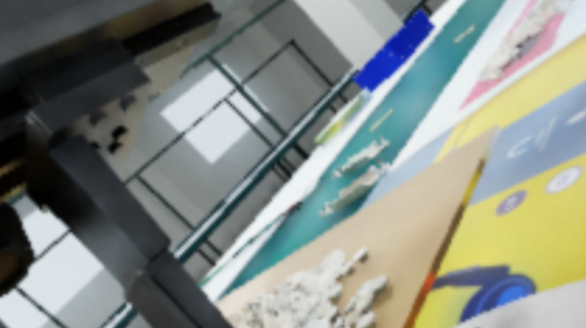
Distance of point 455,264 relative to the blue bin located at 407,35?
Best guess: 1051 millimeters.
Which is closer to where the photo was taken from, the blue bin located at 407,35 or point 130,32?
Pretty sure it's point 130,32.
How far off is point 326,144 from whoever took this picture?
The camera is 1072 millimeters from point 326,144.
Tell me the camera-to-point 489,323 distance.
Depth: 139 millimeters.
